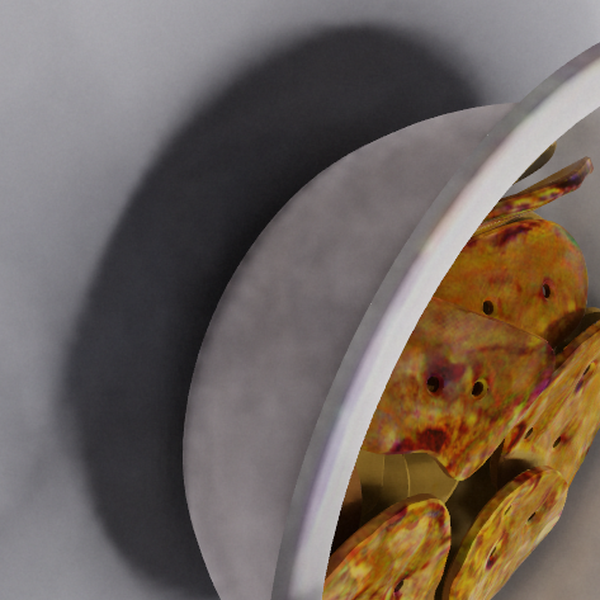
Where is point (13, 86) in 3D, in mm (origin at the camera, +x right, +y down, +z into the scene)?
(-41, -30, 167)

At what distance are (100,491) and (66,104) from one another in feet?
0.226

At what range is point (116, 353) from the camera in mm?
195

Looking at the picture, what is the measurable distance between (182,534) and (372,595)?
40mm

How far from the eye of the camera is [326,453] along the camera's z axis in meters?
0.145

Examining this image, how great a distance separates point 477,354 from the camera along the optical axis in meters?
0.210

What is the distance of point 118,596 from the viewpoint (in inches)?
8.34

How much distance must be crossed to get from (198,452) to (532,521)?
8.9 cm

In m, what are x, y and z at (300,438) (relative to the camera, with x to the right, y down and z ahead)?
(0.000, 0.020, 0.165)

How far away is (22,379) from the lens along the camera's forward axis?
0.182 metres

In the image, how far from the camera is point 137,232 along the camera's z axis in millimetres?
191

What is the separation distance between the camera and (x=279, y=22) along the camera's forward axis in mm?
201

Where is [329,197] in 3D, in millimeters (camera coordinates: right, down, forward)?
(5, -16, 189)

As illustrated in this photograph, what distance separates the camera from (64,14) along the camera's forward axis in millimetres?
170

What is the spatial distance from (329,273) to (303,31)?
5.3 centimetres

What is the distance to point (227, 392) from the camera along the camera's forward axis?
18.3 cm
